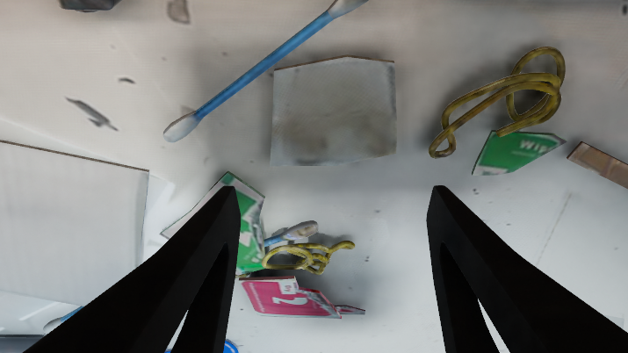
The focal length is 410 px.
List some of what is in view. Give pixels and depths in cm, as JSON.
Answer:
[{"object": "stained white wipe", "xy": [319, 112], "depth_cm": 12.6}, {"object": "pink wipe packet", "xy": [263, 299], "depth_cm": 18.1}]

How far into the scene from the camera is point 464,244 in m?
0.085

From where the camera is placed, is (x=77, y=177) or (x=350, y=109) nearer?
(x=350, y=109)

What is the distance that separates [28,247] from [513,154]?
187 mm

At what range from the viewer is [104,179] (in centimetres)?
14.7

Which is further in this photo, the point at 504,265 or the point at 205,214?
the point at 205,214

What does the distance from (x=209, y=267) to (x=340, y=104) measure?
62 millimetres

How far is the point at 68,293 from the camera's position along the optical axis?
0.186 m

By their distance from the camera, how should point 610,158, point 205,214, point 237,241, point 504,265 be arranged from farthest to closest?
1. point 610,158
2. point 237,241
3. point 205,214
4. point 504,265

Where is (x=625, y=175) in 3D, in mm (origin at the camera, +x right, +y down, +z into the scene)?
(110, -1, 139)

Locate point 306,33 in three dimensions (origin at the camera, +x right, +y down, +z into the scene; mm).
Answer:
(-2, -39, 109)

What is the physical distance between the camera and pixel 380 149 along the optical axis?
135 mm

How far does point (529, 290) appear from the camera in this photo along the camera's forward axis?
0.067 metres

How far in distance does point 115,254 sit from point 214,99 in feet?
0.283

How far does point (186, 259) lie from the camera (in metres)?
0.078

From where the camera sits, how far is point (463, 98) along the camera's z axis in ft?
0.397

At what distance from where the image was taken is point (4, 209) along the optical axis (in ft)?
0.514

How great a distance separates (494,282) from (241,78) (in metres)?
0.085
